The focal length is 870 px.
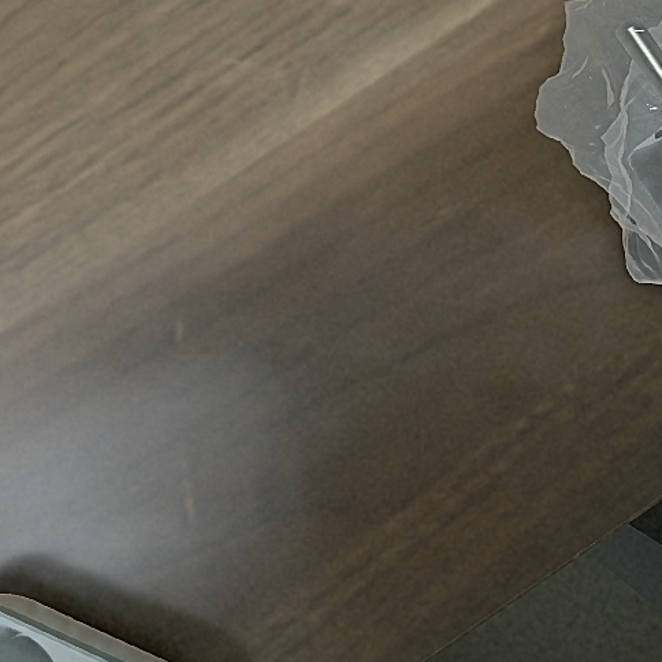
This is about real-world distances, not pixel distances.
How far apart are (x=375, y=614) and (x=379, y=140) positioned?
0.334ft

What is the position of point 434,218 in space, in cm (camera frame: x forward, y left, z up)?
(19.0, -2.2, 2.5)

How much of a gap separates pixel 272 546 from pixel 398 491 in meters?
0.029

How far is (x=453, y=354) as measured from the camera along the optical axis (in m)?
0.191

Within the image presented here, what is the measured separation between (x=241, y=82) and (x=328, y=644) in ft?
0.401

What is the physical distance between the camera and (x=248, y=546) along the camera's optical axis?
189mm

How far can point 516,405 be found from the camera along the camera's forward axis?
19.2 cm

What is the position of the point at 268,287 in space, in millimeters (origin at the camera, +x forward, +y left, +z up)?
(188, 14, 9)

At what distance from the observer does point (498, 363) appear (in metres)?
0.192

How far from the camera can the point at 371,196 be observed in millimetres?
189

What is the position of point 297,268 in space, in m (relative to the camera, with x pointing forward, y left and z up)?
(0.188, 0.007, 0.014)

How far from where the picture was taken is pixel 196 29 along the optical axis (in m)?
0.185

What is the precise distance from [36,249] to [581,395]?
0.400 feet

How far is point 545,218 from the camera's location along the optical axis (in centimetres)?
19.1

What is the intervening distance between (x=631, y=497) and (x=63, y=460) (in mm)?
122

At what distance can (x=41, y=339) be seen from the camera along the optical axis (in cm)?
18.5

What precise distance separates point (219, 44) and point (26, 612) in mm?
124

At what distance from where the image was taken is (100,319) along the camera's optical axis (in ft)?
0.610
